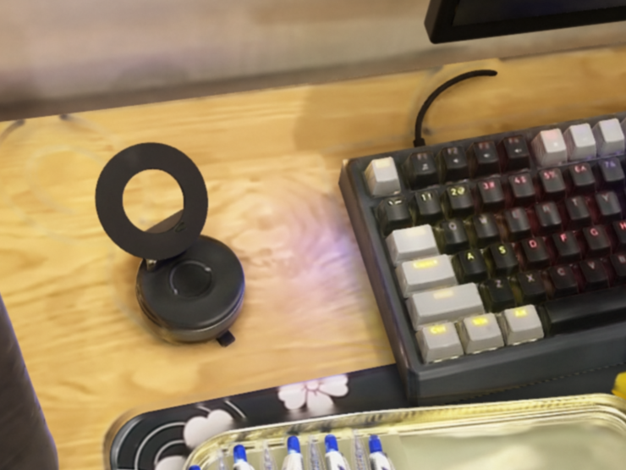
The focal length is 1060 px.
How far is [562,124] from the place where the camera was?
2.136 ft

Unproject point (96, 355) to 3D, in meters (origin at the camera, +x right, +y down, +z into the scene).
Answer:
(-0.119, 0.066, 0.581)

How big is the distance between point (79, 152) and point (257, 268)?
0.435ft

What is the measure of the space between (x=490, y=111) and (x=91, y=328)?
290 millimetres

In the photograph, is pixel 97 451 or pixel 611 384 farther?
pixel 611 384

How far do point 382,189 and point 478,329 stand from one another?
98mm

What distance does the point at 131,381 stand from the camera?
57.5cm

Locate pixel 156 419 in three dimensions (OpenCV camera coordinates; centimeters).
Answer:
(-8.3, 9.8, 56.4)

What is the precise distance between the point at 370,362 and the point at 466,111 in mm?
190

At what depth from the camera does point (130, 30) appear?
2.190 ft

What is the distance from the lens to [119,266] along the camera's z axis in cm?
60.9

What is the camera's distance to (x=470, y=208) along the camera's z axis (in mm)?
607

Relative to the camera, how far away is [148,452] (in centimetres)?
55.4

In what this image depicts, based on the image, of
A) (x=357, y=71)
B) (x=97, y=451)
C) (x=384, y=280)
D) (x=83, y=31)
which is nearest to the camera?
(x=97, y=451)

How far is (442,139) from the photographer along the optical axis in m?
0.675

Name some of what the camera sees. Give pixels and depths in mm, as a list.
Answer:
- black phone holder (188,285): 580 mm
- pen (380,469): 549 mm

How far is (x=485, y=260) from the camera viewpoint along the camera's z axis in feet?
1.974
